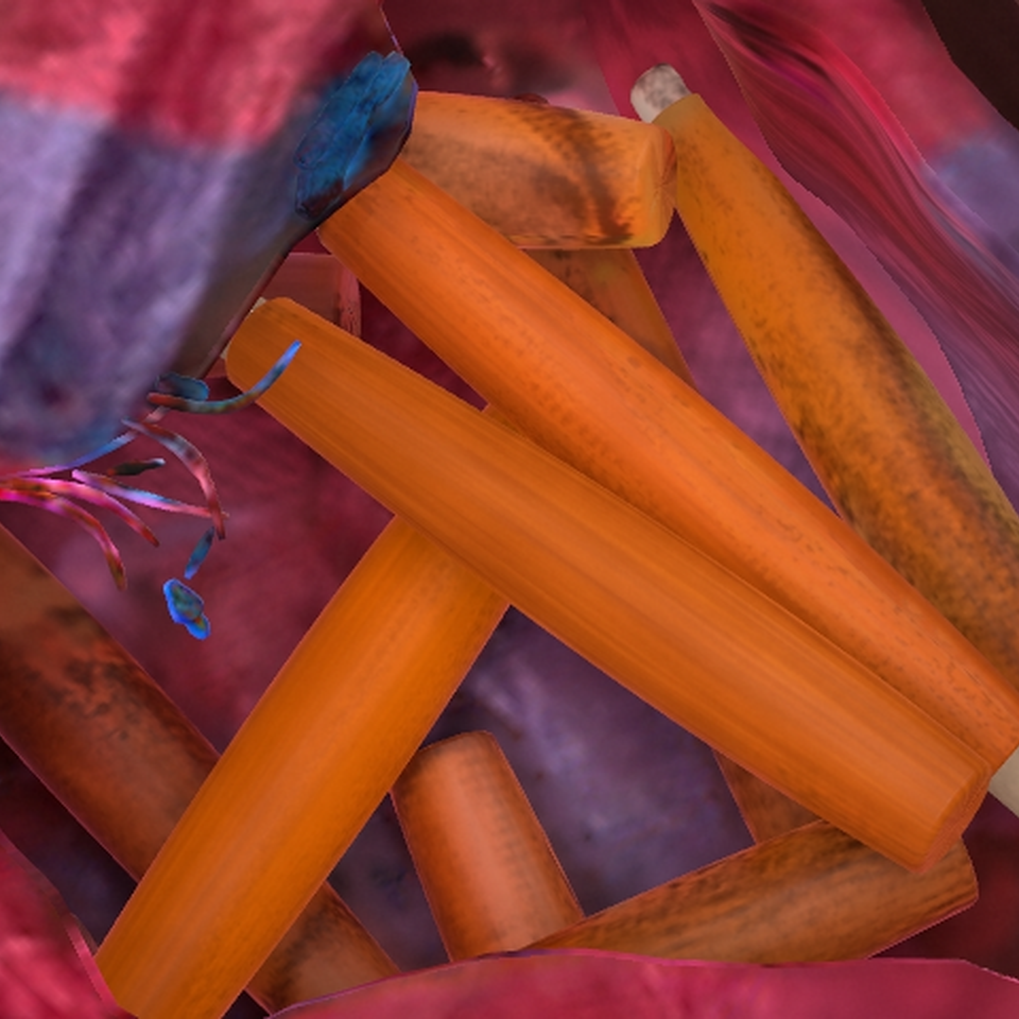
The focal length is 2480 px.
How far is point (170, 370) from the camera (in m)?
0.42
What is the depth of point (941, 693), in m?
0.45
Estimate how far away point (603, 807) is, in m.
0.49
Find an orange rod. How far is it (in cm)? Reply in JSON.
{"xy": [850, 739], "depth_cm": 42.3}
